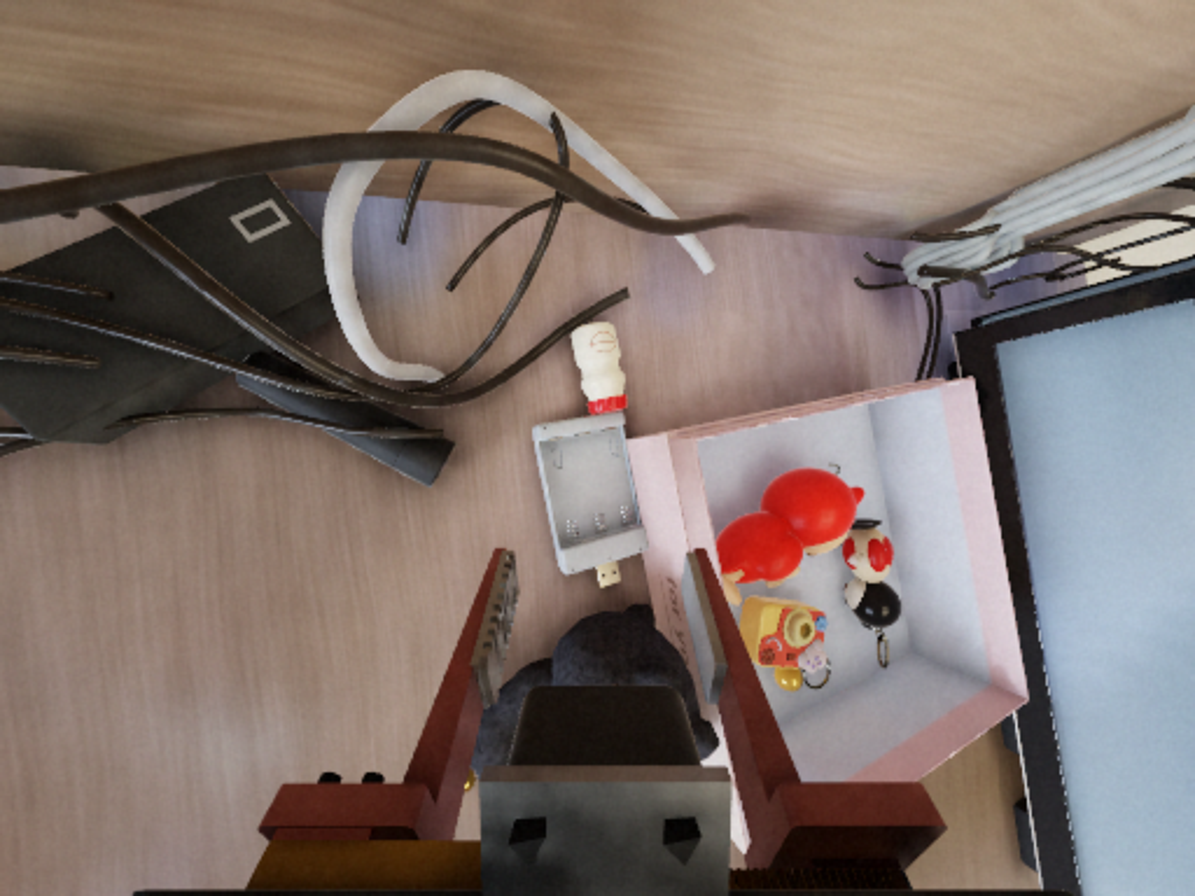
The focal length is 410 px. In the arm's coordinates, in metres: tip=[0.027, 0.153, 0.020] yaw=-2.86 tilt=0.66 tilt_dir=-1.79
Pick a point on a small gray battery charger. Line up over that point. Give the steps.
Small gray battery charger: pixel (582, 470)
Spot straight below the gripper: (549, 535)
Gap right in the image ≈ 0.016 m
Gap up in the image ≈ 0.034 m
Image right, in the arm's axes = (cos(yaw), sin(yaw)) = (cos(-2.86), sin(-2.86)) = (-0.961, -0.278)
Image up, in the arm's axes = (-sin(yaw), cos(yaw)) = (0.278, -0.961)
Move = gap right × image right + gap up × image up = 0.016 × (-0.961, -0.278) + 0.034 × (0.278, -0.961) = (-0.006, -0.037) m
Target = tip + move = (0.027, 0.153) + (-0.006, -0.037) = (0.021, 0.116) m
Distance to move = √((-0.006)² + (-0.037)²) = 0.037 m
Lined up to begin with (within 0.02 m)? 0.037 ≥ 0.02, so no
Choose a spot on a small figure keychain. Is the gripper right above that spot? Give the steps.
Small figure keychain: pixel (864, 554)
Spot straight below the gripper: (549, 535)
Gap right in the image ≈ 0.197 m
Gap up in the image ≈ -0.020 m
Image right, in the arm's axes = (cos(yaw), sin(yaw)) = (cos(-2.86), sin(-2.86)) = (-0.961, -0.278)
Image up, in the arm's axes = (-sin(yaw), cos(yaw)) = (0.278, -0.961)
Move = gap right × image right + gap up × image up = 0.197 × (-0.961, -0.278) + (-0.020) × (0.278, -0.961) = (-0.195, -0.036) m
Target = tip + move = (0.027, 0.153) + (-0.195, -0.036) = (-0.168, 0.117) m
Distance to move = √((-0.195)² + (-0.036)²) = 0.198 m
Lined up (within 0.02 m)? 0.198 ≥ 0.02, so no
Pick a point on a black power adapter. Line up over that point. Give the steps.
Black power adapter: pixel (124, 372)
Spot straight below the gripper: (549, 535)
Gap right in the image ≈ -0.152 m
Gap up in the image ≈ 0.068 m
Image right, in the arm's axes = (cos(yaw), sin(yaw)) = (cos(-2.86), sin(-2.86)) = (-0.961, -0.278)
Image up, in the arm's axes = (-sin(yaw), cos(yaw)) = (0.278, -0.961)
Move = gap right × image right + gap up × image up = -0.152 × (-0.961, -0.278) + 0.068 × (0.278, -0.961) = (0.165, -0.023) m
Target = tip + move = (0.027, 0.153) + (0.165, -0.023) = (0.192, 0.130) m
Distance to move = √(0.165² + (-0.023)²) = 0.167 m
Lined up to begin with (within 0.02 m)? 0.167 ≥ 0.02, so no
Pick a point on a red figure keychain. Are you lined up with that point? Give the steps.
Red figure keychain: pixel (820, 512)
Spot straight below the gripper: (549, 535)
Gap right in the image ≈ 0.131 m
Gap up in the image ≈ 0.012 m
Image right, in the arm's axes = (cos(yaw), sin(yaw)) = (cos(-2.86), sin(-2.86)) = (-0.961, -0.278)
Image up, in the arm's axes = (-sin(yaw), cos(yaw)) = (0.278, -0.961)
Move = gap right × image right + gap up × image up = 0.131 × (-0.961, -0.278) + 0.012 × (0.278, -0.961) = (-0.123, -0.048) m
Target = tip + move = (0.027, 0.153) + (-0.123, -0.048) = (-0.096, 0.105) m
Distance to move = √((-0.123)² + (-0.048)²) = 0.132 m
Lined up (within 0.02 m)? 0.132 ≥ 0.02, so no
